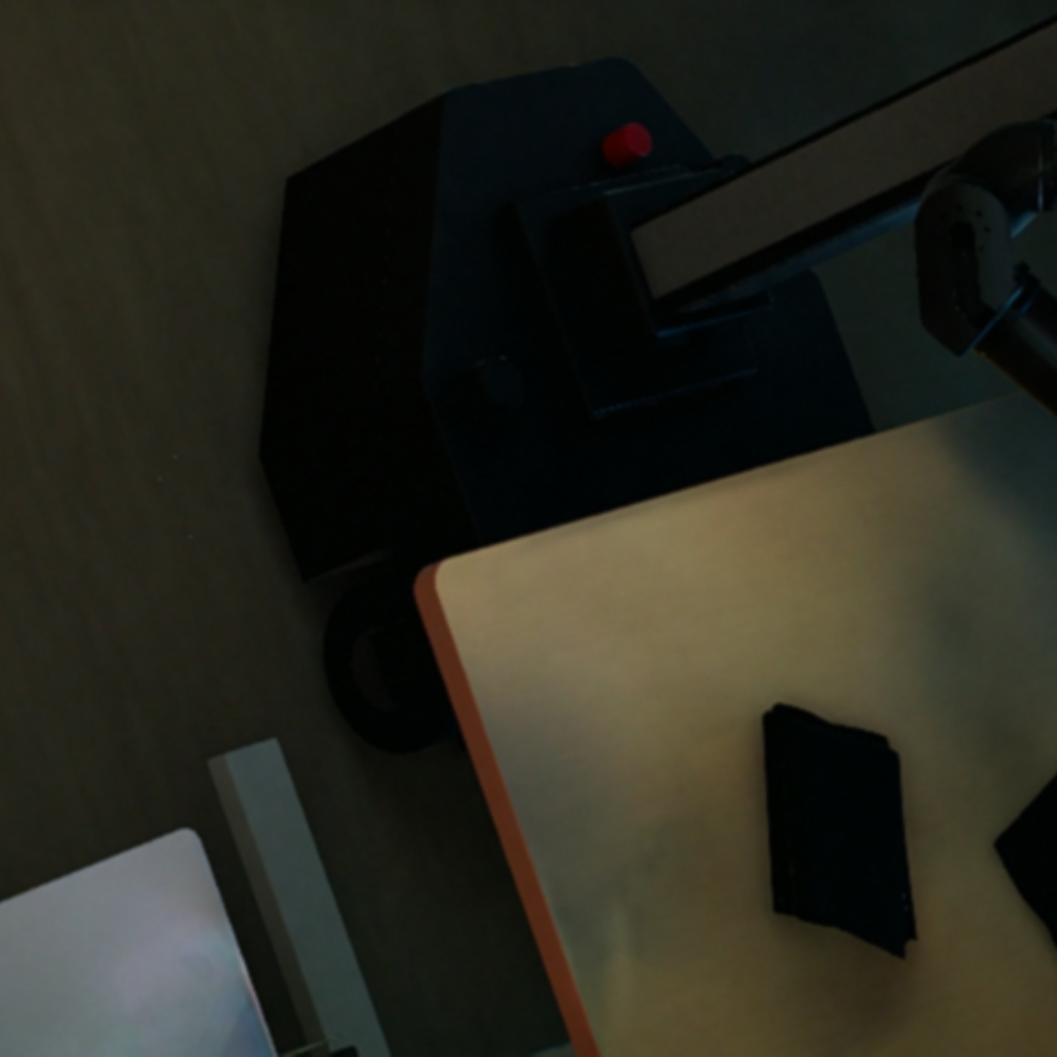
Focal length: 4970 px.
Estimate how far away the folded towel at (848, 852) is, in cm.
426.7
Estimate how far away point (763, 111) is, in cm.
546.7
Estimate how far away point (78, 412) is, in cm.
468.6
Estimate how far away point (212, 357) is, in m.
4.819
